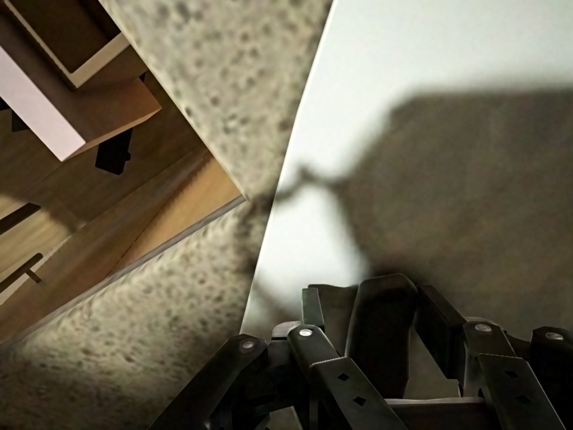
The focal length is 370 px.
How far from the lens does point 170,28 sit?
13.3 cm

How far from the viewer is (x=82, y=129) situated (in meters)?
0.191

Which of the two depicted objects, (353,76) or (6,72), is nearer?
(353,76)

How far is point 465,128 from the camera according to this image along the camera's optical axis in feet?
0.450

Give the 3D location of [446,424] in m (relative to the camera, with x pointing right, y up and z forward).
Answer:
(0.036, -0.047, 0.083)

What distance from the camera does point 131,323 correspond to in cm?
19.0

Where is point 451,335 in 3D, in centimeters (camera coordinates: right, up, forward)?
(5.7, -4.2, 12.7)

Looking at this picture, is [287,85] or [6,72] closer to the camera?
[287,85]

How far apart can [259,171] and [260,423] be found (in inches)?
3.63

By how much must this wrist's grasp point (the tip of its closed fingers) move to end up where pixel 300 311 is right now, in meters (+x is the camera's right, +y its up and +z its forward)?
(-0.029, -0.005, 0.008)

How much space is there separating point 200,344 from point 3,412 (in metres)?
0.135

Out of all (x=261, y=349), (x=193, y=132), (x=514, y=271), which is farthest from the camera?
(x=193, y=132)

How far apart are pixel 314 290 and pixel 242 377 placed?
0.208ft

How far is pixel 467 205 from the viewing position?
150 mm

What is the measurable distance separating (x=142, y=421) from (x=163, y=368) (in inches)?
1.88

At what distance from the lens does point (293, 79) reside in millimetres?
139

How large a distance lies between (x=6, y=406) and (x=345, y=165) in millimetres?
242

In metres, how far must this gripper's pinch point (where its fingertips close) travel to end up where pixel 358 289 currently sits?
0.010

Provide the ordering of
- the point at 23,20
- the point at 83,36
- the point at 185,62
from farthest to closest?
the point at 83,36 → the point at 23,20 → the point at 185,62

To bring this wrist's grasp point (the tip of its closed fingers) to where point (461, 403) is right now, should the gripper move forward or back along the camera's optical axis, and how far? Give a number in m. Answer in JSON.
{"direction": "back", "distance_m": 0.077}

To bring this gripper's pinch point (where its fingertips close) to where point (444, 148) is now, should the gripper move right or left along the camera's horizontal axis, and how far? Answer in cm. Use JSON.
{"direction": "right", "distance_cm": 2.4}

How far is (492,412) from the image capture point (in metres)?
0.081

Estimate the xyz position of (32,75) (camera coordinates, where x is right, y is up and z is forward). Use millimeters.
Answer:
(-124, 68, 179)

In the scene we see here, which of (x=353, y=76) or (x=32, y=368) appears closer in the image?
(x=353, y=76)

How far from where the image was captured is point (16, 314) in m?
0.444

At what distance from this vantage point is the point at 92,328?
191 millimetres

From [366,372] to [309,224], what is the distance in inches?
2.93
